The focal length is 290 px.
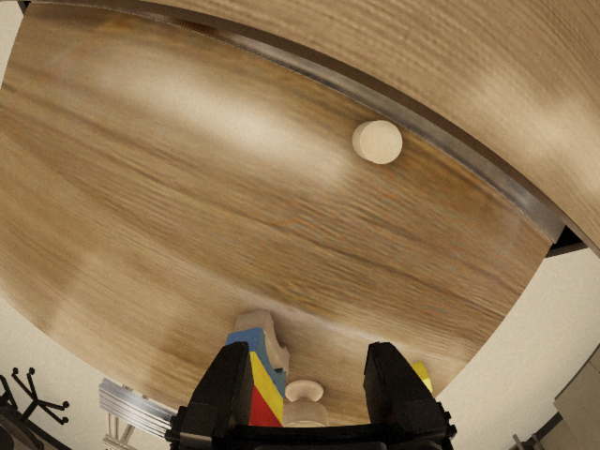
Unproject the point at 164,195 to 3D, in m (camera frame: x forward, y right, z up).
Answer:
(0.221, -0.111, 0.024)

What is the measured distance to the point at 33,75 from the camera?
0.180 meters

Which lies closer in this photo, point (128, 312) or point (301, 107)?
point (301, 107)

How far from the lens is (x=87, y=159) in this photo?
21.0cm

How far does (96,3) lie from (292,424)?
0.323m

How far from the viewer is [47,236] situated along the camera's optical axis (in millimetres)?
233

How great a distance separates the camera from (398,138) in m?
0.177

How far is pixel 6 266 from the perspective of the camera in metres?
0.248

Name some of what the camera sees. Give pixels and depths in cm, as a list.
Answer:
- blue block (254, 345): 20.1 cm
- wooden egg cup (307, 406): 24.2 cm
- light wooden cylinder (382, 150): 18.0 cm

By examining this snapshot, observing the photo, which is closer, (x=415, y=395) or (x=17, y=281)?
(x=415, y=395)

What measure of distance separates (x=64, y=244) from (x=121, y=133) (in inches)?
5.55

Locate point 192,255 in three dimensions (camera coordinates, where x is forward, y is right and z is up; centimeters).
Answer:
(23.7, -9.2, -2.6)

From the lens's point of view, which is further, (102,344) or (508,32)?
(102,344)

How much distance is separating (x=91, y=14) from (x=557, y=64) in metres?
0.331

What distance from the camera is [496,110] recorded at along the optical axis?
7.7 cm

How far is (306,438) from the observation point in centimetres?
8.0

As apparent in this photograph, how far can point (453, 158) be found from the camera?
8.28 inches

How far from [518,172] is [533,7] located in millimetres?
68
